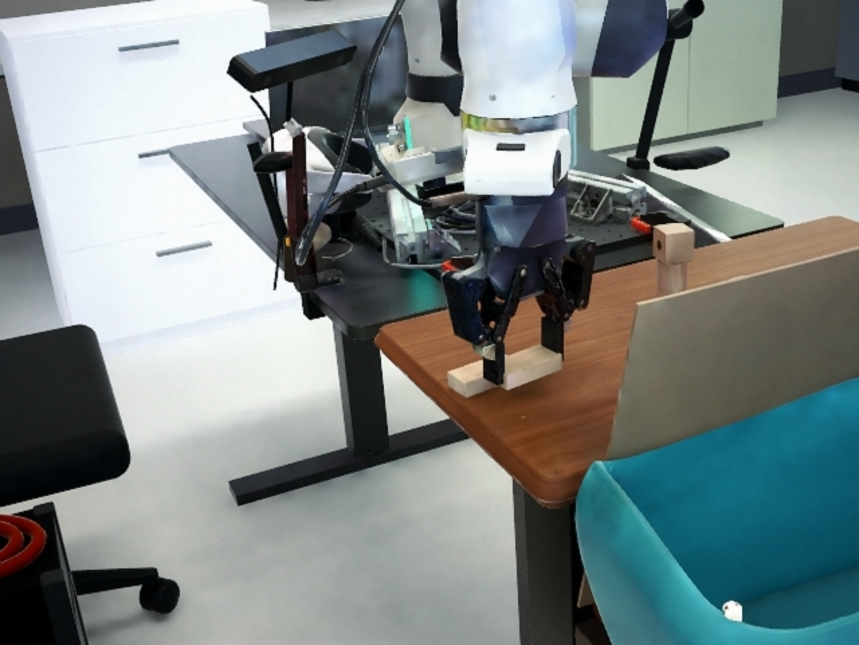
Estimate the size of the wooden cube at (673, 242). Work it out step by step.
Physical size: about 3.9 cm
Edge pixels: (673, 223), (673, 263)
Size in the image = 263 - 223 = 40 px
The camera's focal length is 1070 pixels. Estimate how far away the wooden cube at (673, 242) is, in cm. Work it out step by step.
Distance from the camera = focal length * physical size / size in the image = 1070 * 3.9 / 40 = 104.3 cm
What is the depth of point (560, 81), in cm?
77.7
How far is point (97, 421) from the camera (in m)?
1.514
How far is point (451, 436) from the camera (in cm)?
230.7
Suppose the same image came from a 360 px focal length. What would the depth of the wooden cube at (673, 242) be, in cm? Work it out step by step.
Distance from the camera = focal length * physical size / size in the image = 360 * 3.9 / 40 = 35.1 cm
